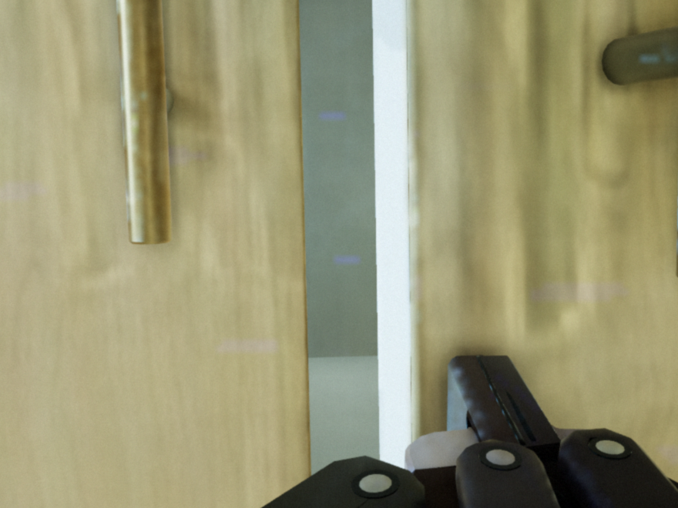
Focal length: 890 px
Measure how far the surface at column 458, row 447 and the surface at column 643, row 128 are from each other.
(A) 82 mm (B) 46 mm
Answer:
(A) 82 mm
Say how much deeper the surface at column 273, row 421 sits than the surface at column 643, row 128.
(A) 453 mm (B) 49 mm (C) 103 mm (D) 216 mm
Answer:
(C) 103 mm
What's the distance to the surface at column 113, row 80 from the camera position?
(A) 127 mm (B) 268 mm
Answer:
(B) 268 mm
